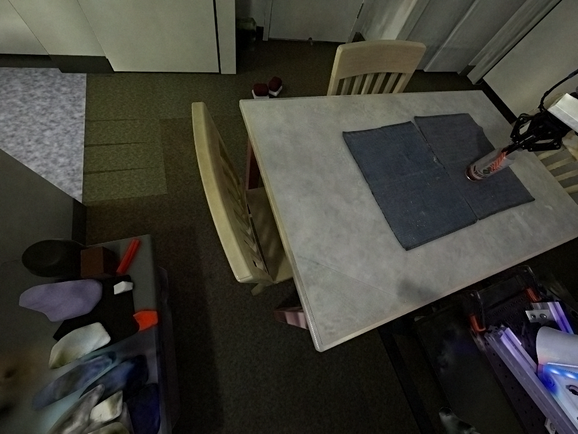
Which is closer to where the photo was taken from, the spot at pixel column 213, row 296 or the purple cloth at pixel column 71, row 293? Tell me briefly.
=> Should be the purple cloth at pixel column 71, row 293.
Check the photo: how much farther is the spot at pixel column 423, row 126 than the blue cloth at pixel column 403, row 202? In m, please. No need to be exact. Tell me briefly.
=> The gap is 0.17m.
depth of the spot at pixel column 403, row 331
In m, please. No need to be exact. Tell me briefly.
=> Around 0.98m.
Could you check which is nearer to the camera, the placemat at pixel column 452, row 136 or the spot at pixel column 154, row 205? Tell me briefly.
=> That's the placemat at pixel column 452, row 136.
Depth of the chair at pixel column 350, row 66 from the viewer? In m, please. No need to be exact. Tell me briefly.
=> Around 0.79m.
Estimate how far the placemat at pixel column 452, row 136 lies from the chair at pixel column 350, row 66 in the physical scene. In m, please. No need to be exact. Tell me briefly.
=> I get 0.49m.
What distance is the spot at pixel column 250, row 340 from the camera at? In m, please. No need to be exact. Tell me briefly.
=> Approximately 1.09m.
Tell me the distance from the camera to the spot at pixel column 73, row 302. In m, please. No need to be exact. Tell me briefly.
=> 0.60m or so.
